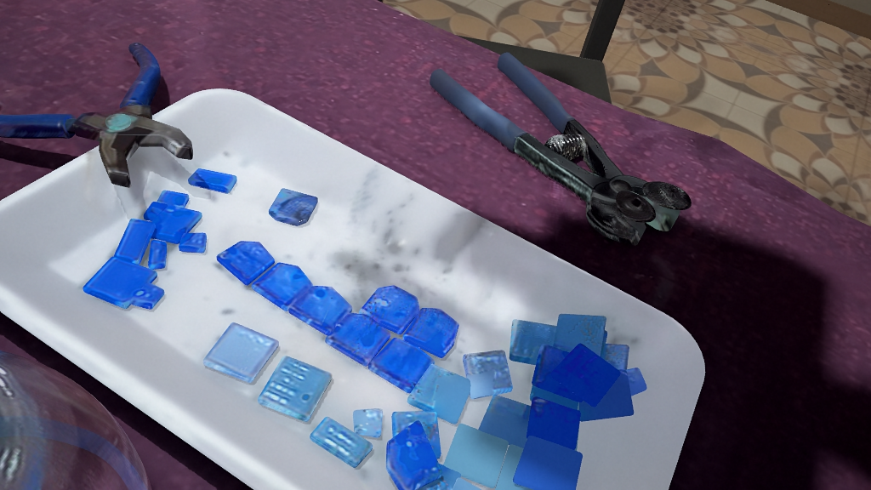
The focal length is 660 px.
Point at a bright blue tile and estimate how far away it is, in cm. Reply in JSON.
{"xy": [149, 297], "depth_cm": 26.7}
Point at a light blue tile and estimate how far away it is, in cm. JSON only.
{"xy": [451, 401], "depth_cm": 25.5}
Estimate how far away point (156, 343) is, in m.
0.26
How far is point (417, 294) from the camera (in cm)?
29.4
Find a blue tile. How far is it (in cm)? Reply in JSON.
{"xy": [423, 333], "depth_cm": 27.5}
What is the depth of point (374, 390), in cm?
25.8
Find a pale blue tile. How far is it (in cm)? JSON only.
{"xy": [239, 355], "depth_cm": 25.5}
